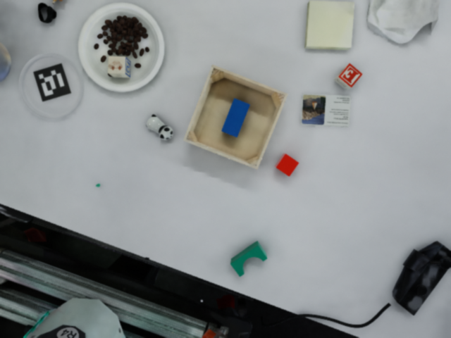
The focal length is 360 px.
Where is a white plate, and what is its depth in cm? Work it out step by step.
Position in the image: (92, 29)
Endpoints: (121, 2), (121, 92)
Apparent span = 92 - 2 = 90 px
True span ~ 15.2 cm
Distance from the camera = focal length * true span / apparent span = 360 * 15.2 / 90 = 60.8 cm
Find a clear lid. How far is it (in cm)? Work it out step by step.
Position in the image: (47, 88)
Endpoints: (51, 52), (51, 119)
Apparent span = 119 - 52 = 67 px
True span ~ 11.7 cm
Distance from the camera = focal length * true span / apparent span = 360 * 11.7 / 67 = 62.9 cm
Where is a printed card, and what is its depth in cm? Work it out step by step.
Position in the image: (336, 108)
Endpoints: (301, 109), (350, 111)
Apparent span = sqrt((350 - 301)**2 + (111 - 109)**2) = 49 px
True span ~ 8.7 cm
Distance from the camera = focal length * true span / apparent span = 360 * 8.7 / 49 = 63.9 cm
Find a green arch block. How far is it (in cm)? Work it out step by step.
Position in the image: (241, 258)
Endpoints: (234, 268), (263, 248)
Apparent span = sqrt((263 - 234)**2 + (268 - 248)**2) = 35 px
True span ~ 6.3 cm
Distance from the camera = focal length * true span / apparent span = 360 * 6.3 / 35 = 64.8 cm
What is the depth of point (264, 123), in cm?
64.5
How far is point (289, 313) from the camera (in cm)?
147.7
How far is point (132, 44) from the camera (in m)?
0.64
